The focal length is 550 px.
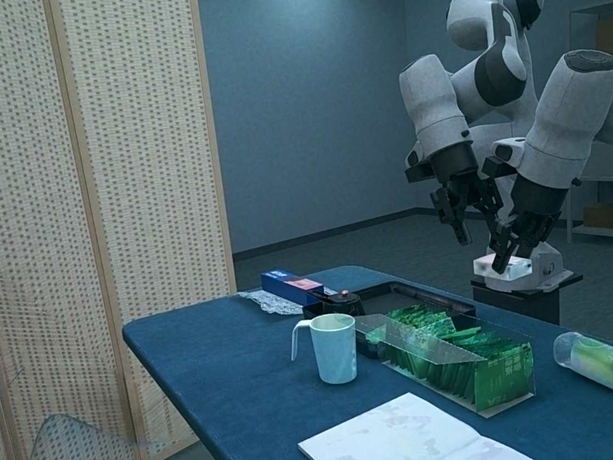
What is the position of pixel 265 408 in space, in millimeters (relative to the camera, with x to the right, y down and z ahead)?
(-66, 285, 875)

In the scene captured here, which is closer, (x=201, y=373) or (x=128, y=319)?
(x=201, y=373)

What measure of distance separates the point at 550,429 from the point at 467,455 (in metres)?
0.135

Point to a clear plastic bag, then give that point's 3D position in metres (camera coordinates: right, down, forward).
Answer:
(264, 298), at (-0.104, 0.170, 1.368)

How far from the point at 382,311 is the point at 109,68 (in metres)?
1.168

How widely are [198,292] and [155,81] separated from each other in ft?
2.488

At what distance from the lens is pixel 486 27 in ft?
3.420

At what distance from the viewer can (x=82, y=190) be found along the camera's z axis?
5.545 feet

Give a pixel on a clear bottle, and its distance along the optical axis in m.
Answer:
(585, 352), 0.860 m

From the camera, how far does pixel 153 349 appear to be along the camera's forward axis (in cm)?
116.0

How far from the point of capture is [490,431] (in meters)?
0.760

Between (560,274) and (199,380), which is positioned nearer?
(199,380)

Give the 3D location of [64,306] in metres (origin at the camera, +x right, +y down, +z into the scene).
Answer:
(-0.696, 0.221, 1.564)

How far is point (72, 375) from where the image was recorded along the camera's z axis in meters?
1.575

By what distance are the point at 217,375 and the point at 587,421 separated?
60.3 cm

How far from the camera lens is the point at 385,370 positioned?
38.02 inches

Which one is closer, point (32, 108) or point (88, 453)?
point (32, 108)

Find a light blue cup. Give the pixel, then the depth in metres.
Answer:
(336, 365), 0.921 metres

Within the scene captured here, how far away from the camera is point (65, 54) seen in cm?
164.0

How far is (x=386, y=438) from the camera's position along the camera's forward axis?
0.752 m
